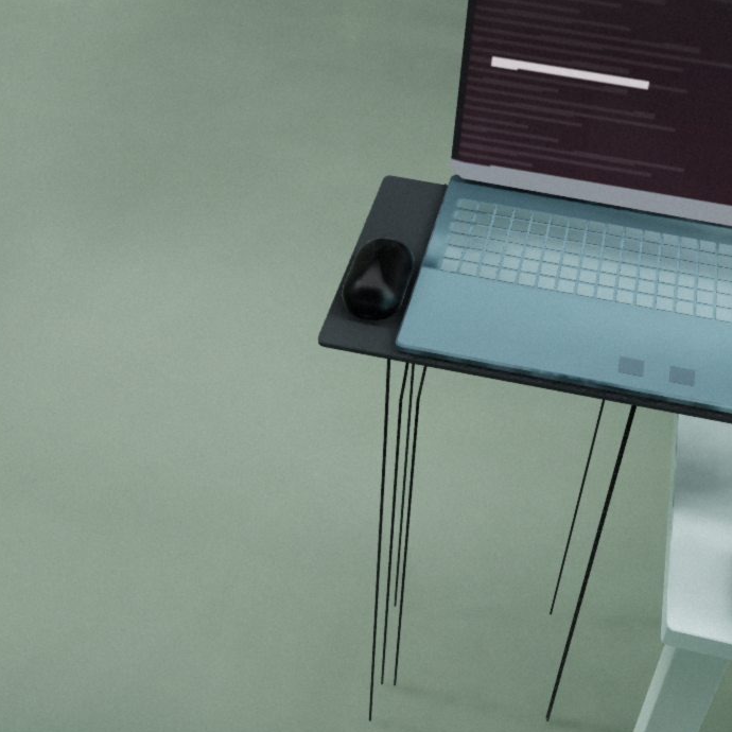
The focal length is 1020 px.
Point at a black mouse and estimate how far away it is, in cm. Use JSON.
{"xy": [385, 283], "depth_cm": 92.1}
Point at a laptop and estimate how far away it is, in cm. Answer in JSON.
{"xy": [634, 183], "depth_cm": 102.9}
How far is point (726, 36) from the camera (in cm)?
95.1
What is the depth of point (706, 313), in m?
0.952
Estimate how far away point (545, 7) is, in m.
0.964
